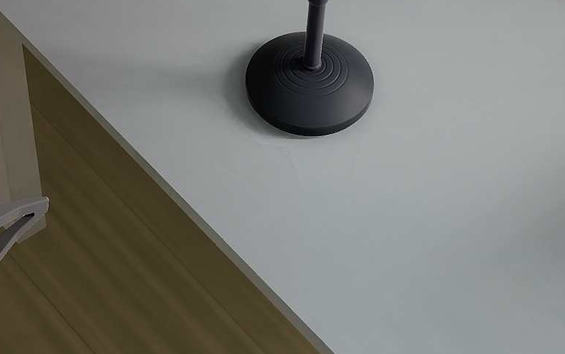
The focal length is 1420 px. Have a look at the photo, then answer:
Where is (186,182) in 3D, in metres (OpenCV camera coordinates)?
(-0.080, 0.005, 1.186)

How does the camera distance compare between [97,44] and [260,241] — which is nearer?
[260,241]

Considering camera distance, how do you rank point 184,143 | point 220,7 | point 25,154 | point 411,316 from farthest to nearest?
point 25,154, point 220,7, point 184,143, point 411,316

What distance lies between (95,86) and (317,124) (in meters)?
0.20

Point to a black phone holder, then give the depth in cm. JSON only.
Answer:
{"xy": [290, 98], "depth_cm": 121.5}

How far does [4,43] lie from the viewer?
1.72m

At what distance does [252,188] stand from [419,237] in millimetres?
144

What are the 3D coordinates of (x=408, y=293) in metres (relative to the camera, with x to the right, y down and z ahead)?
(0.100, 0.092, 1.131)

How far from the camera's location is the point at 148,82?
4.102ft

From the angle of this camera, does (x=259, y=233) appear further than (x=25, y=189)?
No

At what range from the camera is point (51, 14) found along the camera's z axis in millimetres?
1294

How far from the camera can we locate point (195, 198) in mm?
1176

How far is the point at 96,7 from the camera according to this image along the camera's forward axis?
4.272 feet

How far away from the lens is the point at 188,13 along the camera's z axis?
1304 mm

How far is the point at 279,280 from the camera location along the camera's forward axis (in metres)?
1.13

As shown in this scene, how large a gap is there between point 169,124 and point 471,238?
27.5 cm

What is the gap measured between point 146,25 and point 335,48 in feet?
0.58

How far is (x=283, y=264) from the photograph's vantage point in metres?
1.14
